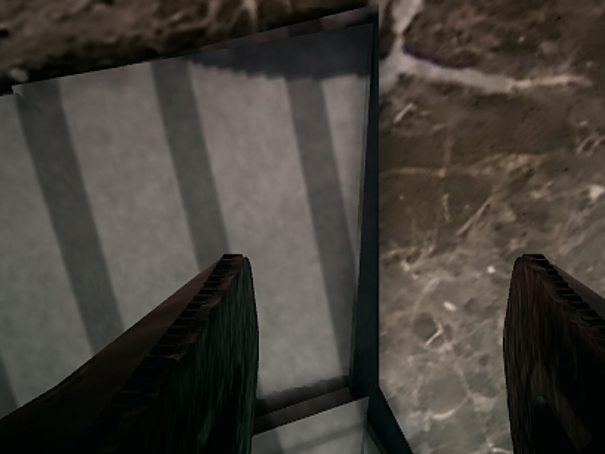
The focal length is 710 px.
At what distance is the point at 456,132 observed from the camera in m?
0.16

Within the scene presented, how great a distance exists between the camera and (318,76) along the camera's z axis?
0.485 feet

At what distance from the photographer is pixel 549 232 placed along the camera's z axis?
168mm

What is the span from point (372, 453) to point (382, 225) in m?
0.05

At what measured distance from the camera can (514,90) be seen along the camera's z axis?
0.523ft

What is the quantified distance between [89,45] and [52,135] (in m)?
0.02

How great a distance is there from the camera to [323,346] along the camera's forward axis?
162 mm

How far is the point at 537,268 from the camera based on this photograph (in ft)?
0.25

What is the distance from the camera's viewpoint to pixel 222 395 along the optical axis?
0.07m

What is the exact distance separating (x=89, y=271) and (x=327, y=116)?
61 mm

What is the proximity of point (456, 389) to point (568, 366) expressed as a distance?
0.12 meters

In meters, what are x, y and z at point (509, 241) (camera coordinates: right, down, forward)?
(0.050, 0.004, 0.168)

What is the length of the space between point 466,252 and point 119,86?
0.283ft

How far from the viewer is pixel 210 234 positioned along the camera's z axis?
6.10 inches

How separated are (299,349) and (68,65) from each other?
0.259ft

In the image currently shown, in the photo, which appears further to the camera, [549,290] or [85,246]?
[85,246]

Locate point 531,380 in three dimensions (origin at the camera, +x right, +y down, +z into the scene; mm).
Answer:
(25, 17, 77)

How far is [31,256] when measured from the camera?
0.15 meters

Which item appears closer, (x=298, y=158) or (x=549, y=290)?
(x=549, y=290)

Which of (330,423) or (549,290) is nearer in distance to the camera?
(549,290)

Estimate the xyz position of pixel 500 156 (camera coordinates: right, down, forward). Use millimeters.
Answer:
(46, -17, 163)
